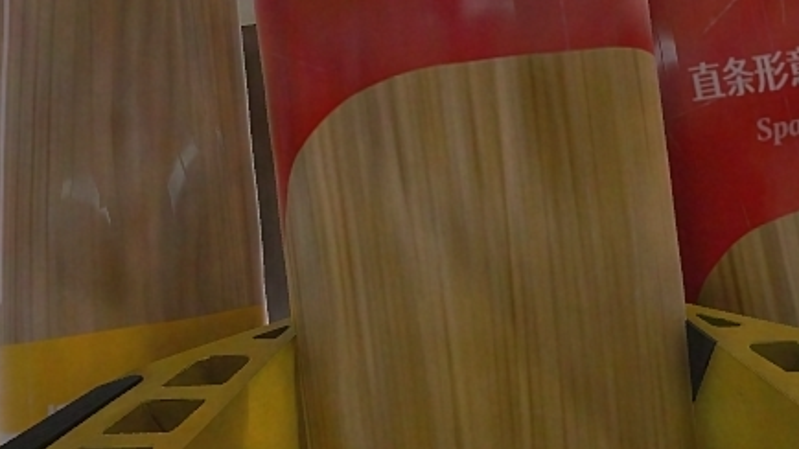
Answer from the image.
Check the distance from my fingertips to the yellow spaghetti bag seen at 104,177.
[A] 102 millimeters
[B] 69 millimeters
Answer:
[A]
